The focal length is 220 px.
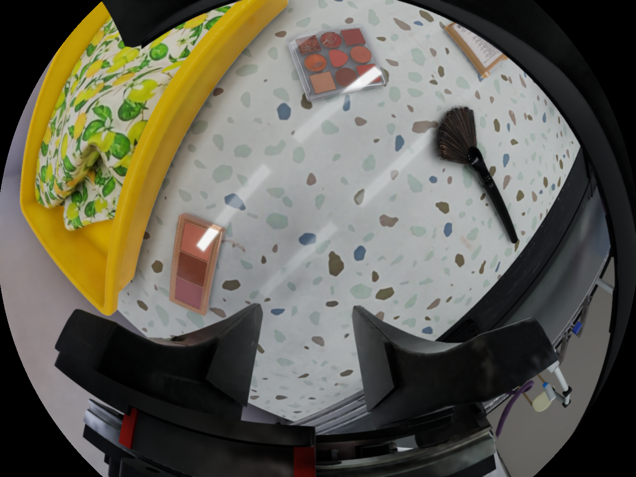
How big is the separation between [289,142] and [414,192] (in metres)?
0.122

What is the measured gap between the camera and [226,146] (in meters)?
0.169

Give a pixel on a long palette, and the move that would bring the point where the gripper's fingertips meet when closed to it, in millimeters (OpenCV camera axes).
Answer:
(192, 288), offset (-121, 9, 60)

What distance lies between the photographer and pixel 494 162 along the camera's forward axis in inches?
7.26

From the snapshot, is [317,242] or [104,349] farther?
[317,242]

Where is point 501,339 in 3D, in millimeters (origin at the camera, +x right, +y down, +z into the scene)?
(34, 18, 28)

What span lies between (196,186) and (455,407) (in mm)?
355

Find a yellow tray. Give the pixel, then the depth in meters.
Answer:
[97, 270], 0.164 meters

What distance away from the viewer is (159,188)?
170 millimetres

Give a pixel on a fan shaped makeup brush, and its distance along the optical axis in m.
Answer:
[461, 120], 0.162 m

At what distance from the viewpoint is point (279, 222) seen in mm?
193

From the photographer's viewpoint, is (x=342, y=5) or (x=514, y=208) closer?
(x=342, y=5)

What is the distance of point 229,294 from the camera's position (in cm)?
21.4

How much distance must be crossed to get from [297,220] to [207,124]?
121mm

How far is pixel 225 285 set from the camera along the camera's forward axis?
211 mm

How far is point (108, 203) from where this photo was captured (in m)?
0.161

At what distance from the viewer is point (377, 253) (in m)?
0.209

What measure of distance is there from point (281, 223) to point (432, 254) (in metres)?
0.158

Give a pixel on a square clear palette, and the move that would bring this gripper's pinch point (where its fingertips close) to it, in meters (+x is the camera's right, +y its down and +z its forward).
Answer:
(322, 75), offset (0.012, -0.173, 0.007)

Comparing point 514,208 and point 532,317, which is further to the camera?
point 514,208

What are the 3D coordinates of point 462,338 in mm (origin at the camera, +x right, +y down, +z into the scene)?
(208, 144, 249)
